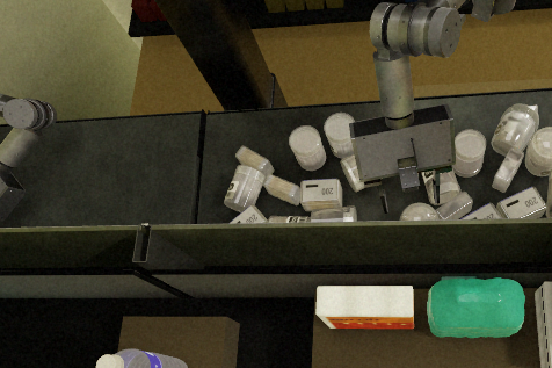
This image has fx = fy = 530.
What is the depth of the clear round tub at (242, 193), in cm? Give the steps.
True size ≈ 7.7 cm
Opposite edges: (236, 211), (249, 176)
Size in the image = √((249 − 236)² + (211 − 176)²) = 37 px
Depth = focal length × true size ÷ size in the image = 530 × 7.7 ÷ 37 = 110.3 cm
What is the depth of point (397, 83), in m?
0.713
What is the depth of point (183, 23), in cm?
127.7
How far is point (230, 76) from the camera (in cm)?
147.1
